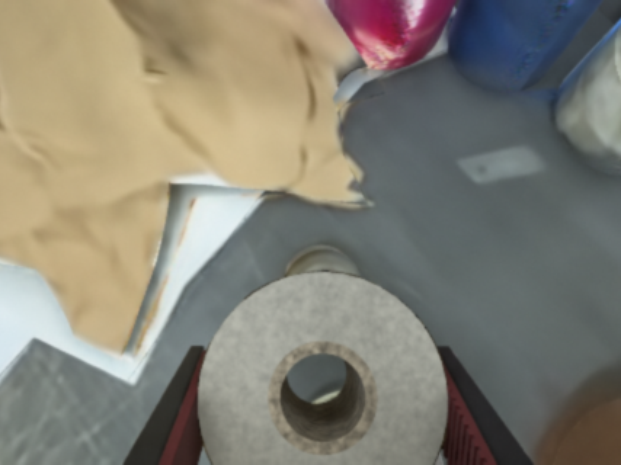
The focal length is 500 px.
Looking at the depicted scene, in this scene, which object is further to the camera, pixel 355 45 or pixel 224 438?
pixel 355 45

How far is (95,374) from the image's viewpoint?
29.2cm

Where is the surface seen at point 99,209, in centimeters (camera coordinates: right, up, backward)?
(-12.2, 1.3, -28.4)

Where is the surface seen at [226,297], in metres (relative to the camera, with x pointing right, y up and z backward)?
(-0.051, -0.039, -0.301)

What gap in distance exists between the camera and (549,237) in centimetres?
31.0

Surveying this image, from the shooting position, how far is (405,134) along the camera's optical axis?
32.1 cm

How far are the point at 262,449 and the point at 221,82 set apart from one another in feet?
0.75

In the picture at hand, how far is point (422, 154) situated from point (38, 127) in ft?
0.75

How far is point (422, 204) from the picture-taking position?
313mm

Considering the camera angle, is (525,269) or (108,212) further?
(525,269)

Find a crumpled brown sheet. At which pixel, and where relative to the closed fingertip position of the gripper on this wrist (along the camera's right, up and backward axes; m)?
(38,85), offset (-0.162, 0.134, -0.108)

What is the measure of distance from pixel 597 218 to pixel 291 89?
0.681ft

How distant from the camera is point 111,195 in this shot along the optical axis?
0.28 m

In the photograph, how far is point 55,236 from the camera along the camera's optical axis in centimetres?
28.2

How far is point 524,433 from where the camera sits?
290mm

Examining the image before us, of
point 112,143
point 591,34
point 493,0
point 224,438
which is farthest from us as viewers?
point 591,34

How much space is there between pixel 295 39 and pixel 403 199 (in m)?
0.12

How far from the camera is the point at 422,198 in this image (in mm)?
314
